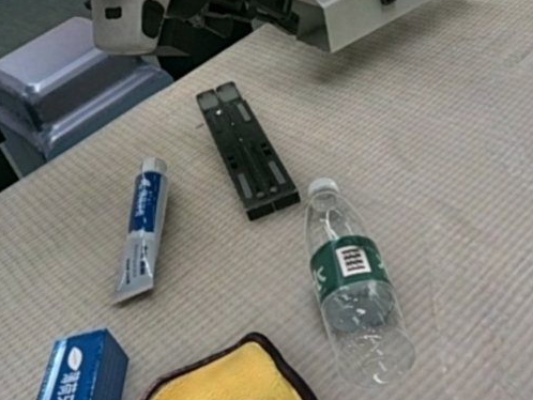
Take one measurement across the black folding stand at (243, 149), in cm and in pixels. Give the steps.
True span ≈ 6.0 cm
Endpoints: (222, 159), (268, 139)
Span in pixels = √((268 - 222)² + (159 - 139)²) = 50 px
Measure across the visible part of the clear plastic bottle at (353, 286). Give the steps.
True span ≈ 6.1 cm
Endpoints: (318, 298), (388, 275)
Span in pixels = √((388 - 318)² + (298 - 275)²) = 74 px
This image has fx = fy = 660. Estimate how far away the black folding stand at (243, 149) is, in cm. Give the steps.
Depth = focal length × true span / span in pixels = 660 × 6.0 / 50 = 79.2 cm
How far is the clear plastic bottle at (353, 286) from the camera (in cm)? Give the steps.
Depth = focal length × true span / span in pixels = 660 × 6.1 / 74 = 54.4 cm
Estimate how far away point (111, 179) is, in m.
0.836
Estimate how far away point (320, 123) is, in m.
0.819
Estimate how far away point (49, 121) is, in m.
1.076
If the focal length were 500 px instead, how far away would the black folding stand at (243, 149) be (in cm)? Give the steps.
Depth = focal length × true span / span in pixels = 500 × 6.0 / 50 = 60.0 cm
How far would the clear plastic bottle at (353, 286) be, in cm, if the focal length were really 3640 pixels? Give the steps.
Depth = focal length × true span / span in pixels = 3640 × 6.1 / 74 = 300.1 cm
